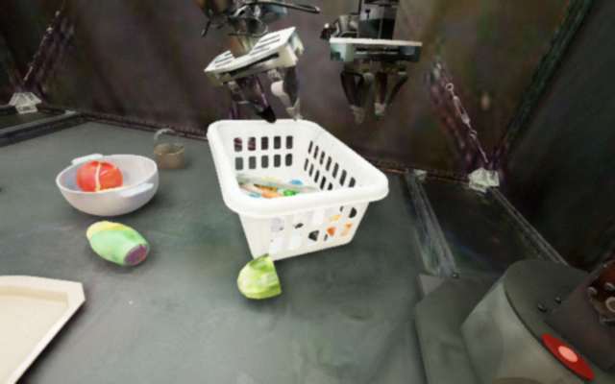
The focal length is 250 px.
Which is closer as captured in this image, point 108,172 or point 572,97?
point 108,172

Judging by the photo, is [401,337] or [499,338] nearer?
[499,338]

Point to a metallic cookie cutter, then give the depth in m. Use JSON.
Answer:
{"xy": [173, 160], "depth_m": 0.493}

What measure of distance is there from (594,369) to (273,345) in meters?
0.228

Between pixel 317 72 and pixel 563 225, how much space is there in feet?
1.651

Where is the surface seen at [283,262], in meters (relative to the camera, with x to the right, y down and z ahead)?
(-0.031, 0.092, 0.329)

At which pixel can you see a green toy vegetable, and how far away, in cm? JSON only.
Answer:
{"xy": [116, 241], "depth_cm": 28.5}

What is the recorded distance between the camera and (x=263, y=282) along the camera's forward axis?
26.2cm

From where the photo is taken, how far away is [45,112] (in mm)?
686

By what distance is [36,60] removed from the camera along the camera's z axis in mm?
615

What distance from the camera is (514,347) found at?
180 mm

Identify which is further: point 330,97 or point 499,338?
point 330,97

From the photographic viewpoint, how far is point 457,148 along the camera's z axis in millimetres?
566

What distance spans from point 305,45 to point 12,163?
0.590 m

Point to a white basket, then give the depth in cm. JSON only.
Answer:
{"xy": [333, 200], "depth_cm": 27.1}

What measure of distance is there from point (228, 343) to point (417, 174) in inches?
19.55

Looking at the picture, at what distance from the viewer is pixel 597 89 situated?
0.359 metres

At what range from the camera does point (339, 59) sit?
354 millimetres

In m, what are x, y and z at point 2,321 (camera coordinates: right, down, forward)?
(-0.277, 0.117, 0.228)

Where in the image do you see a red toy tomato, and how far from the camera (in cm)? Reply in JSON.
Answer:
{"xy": [100, 173], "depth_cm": 36.4}

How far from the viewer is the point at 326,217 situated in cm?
30.6
